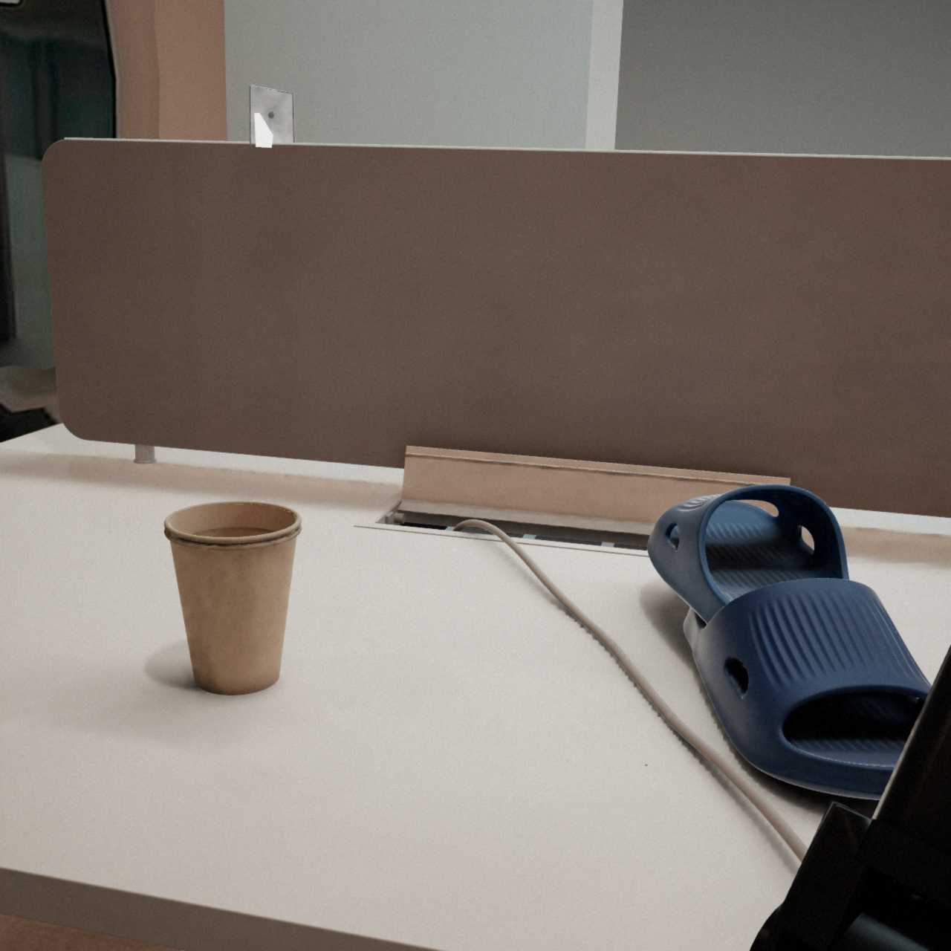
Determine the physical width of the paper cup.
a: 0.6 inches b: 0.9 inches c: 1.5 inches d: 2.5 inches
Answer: d
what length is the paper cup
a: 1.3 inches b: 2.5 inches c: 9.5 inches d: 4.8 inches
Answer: d
